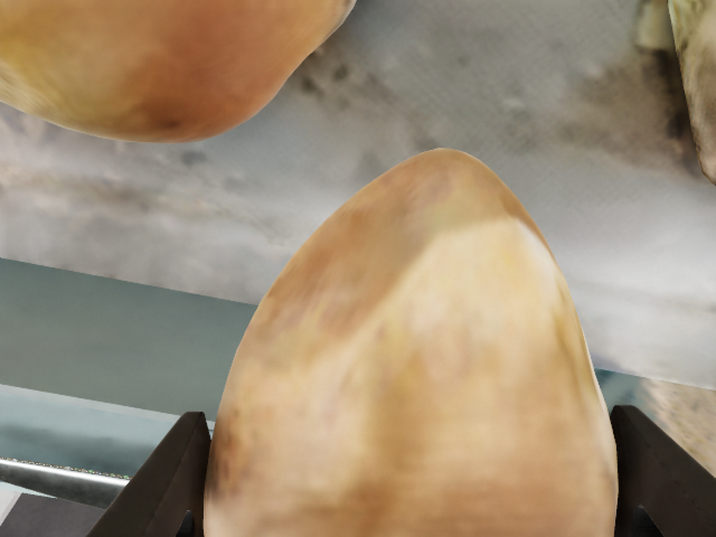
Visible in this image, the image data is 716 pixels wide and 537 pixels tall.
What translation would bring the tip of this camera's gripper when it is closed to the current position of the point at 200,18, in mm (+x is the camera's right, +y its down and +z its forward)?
(-37, -74, 9)

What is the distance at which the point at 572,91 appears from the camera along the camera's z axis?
0.615 feet

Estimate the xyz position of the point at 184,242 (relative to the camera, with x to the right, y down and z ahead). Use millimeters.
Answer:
(-62, -9, 222)

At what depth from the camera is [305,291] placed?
0.092m

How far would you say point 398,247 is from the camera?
3.55 inches

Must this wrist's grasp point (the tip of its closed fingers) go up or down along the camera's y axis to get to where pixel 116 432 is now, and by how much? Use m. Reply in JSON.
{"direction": "down", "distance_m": 0.021}

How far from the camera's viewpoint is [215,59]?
12.8 cm

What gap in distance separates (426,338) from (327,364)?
0.045 ft

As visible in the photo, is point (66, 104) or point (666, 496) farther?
point (66, 104)

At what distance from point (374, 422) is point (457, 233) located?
31mm

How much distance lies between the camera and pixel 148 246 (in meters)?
0.224

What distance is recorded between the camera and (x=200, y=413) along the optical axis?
0.101m

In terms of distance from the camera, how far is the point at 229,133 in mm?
201

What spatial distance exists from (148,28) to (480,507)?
9.5cm

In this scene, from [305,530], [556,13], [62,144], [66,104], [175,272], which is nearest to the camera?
[305,530]

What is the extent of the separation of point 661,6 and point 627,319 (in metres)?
0.107

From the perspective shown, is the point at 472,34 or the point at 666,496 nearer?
the point at 666,496

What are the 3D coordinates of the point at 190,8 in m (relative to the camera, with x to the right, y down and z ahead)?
(-0.030, -0.047, 0.111)

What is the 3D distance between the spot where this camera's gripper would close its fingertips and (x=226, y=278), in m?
0.137

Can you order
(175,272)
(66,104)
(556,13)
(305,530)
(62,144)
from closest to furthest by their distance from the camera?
(305,530), (66,104), (556,13), (62,144), (175,272)

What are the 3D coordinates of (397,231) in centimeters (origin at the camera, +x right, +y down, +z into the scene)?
(0.6, -0.6, 9.2)

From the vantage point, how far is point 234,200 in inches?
8.37

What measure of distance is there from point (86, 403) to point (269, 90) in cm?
10.3

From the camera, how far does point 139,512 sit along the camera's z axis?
0.258ft

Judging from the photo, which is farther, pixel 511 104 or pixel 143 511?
pixel 511 104

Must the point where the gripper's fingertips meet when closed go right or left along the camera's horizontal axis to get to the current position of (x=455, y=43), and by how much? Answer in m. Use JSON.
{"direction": "right", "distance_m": 0.021}

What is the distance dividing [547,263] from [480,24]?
0.115m
